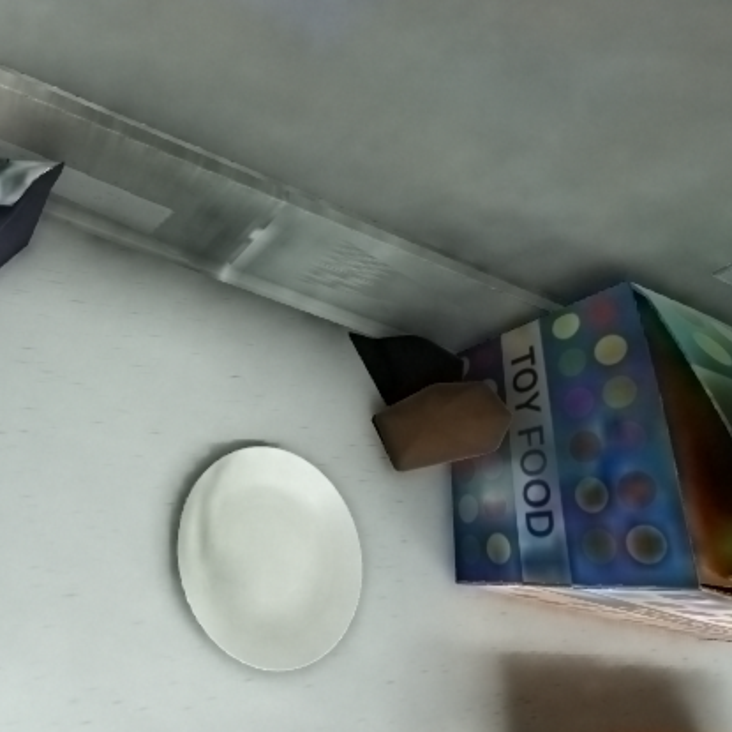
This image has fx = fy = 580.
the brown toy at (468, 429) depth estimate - 46.7 cm
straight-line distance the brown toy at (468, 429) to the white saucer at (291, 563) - 15.9 cm
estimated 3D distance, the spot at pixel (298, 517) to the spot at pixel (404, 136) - 26.8 cm
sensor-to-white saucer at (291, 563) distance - 41.8 cm
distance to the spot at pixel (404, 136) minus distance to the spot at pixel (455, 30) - 5.9 cm
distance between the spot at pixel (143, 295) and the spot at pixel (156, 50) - 18.0 cm
